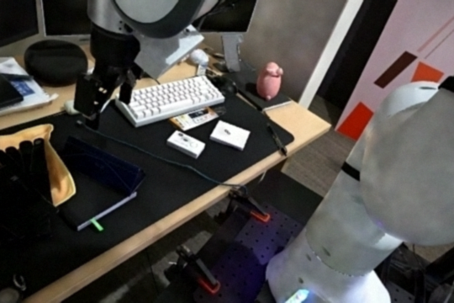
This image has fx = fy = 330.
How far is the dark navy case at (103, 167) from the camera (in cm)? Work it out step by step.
Real span ≈ 17.6 cm
Endpoints: (64, 148), (139, 184)
Apparent span = √((139 − 64)² + (184 − 148)²) = 83 px
Distance from the camera = focal length × real span ÷ apparent span = 330 × 17.6 ÷ 83 = 70.0 cm
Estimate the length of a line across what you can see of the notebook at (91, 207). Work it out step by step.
Real span ≈ 10.0 cm
Endpoints: (84, 227), (100, 182)
Apparent span = √((100 − 84)² + (227 − 182)²) = 48 px
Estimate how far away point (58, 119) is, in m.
0.827
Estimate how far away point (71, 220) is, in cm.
60.6
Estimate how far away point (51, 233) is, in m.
0.592
